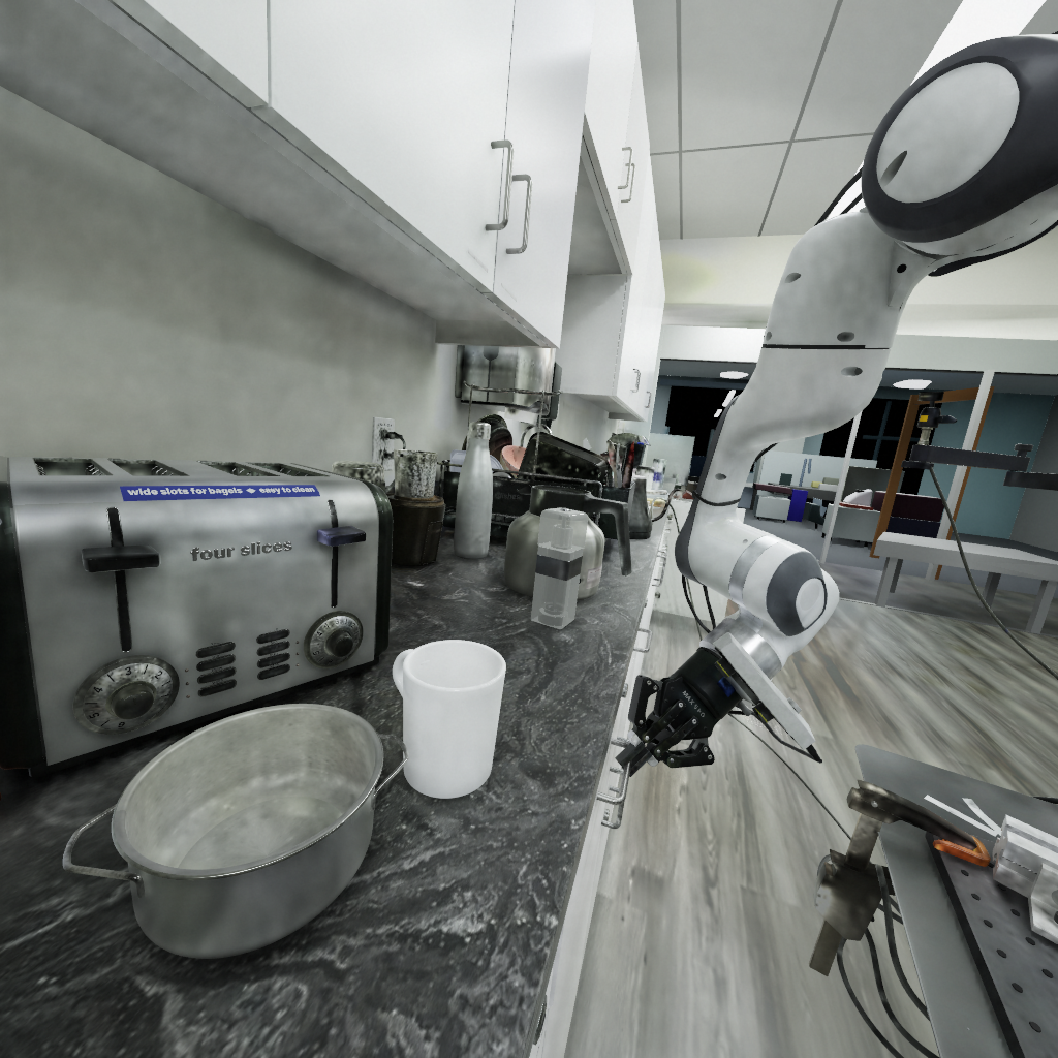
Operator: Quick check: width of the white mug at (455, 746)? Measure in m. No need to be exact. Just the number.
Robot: 0.07
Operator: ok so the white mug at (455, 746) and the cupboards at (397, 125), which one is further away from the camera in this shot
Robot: cupboards
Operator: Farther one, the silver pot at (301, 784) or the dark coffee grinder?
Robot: dark coffee grinder
